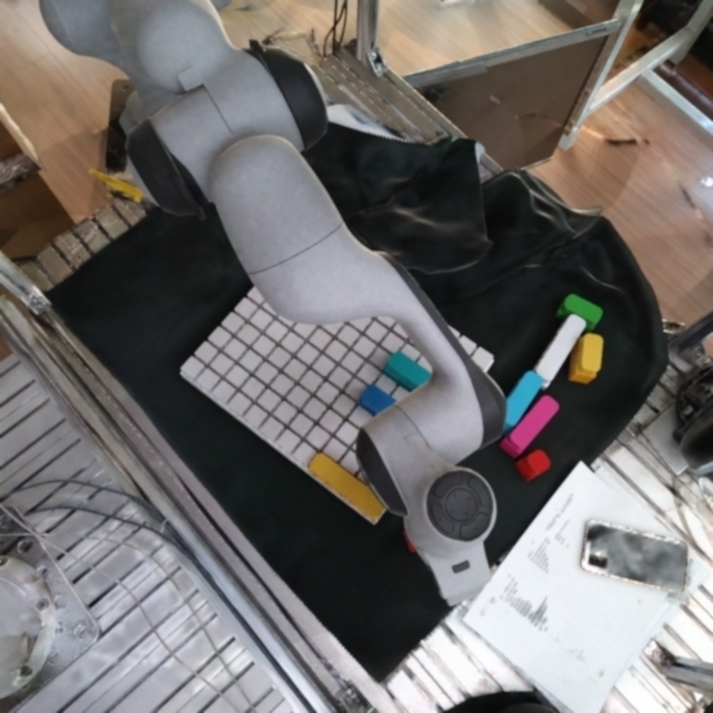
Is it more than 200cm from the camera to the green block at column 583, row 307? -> no
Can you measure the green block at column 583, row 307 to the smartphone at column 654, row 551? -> about 38.8cm
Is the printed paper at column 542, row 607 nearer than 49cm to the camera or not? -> no
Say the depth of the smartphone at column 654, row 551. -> about 99.0cm
